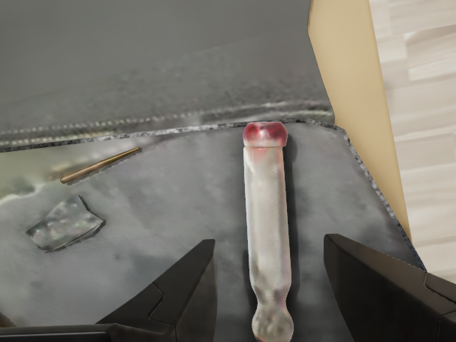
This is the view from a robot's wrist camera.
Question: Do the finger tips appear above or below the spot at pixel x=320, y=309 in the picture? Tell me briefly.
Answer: The finger tips appear above the spot at pixel x=320, y=309 in the picture.

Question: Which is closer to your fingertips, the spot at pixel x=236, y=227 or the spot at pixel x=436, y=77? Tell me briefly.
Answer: Go with the spot at pixel x=236, y=227.

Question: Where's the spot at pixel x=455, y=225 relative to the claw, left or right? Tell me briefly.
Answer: Confirmed: right.

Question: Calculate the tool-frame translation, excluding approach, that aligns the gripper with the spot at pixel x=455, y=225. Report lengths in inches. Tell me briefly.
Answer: It's 10.7 inches to the right and 4.9 inches down.

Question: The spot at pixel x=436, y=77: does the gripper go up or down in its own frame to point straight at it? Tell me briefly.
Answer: Go up.

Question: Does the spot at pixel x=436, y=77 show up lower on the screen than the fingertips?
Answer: No.

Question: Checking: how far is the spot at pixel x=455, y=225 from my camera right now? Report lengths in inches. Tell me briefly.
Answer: Roughly 16.5 inches from the viewpoint.

